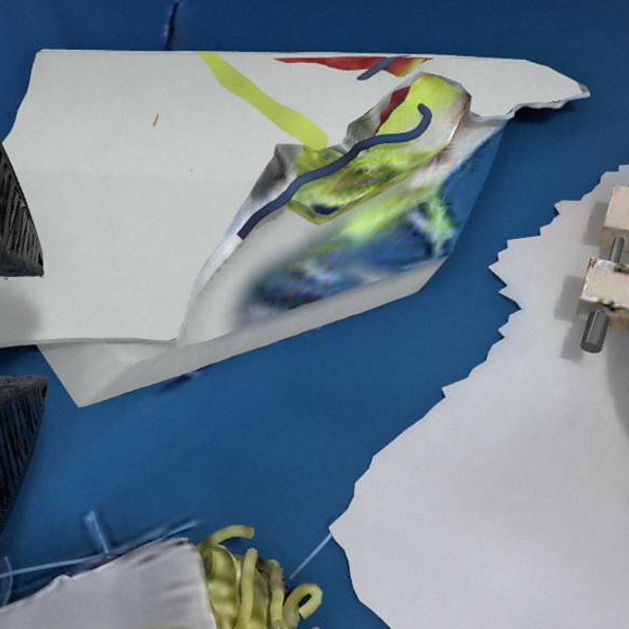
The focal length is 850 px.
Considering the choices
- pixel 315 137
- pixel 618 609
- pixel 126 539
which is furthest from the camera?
pixel 315 137

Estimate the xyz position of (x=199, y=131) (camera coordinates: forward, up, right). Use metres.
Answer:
(0.241, 0.051, -0.032)

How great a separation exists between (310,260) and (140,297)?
0.152 feet

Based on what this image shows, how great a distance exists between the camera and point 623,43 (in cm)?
25.2

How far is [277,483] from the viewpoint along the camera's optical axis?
21.3 cm

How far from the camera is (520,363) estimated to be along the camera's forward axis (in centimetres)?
21.6

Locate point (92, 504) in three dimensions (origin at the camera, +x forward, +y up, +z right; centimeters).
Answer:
(21.6, -4.9, -5.7)

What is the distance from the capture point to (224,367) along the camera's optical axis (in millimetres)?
227

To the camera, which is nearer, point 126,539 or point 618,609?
point 618,609

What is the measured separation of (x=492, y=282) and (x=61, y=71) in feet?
0.471

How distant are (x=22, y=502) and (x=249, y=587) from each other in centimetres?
7.2

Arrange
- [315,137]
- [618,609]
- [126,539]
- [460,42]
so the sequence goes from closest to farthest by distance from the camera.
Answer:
[618,609]
[126,539]
[315,137]
[460,42]

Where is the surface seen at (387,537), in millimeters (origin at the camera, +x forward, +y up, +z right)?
(203, -54, 18)

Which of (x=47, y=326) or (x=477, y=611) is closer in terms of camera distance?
(x=477, y=611)

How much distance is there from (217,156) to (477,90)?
0.075m

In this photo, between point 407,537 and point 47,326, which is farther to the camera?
point 47,326

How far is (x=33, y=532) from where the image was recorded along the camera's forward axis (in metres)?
0.215

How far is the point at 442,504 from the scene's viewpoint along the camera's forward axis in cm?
20.5

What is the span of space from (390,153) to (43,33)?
12.4 centimetres

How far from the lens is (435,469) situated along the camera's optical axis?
0.208m

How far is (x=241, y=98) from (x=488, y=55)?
0.247 ft

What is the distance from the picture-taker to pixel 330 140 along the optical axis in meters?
0.235

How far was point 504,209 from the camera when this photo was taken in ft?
0.772
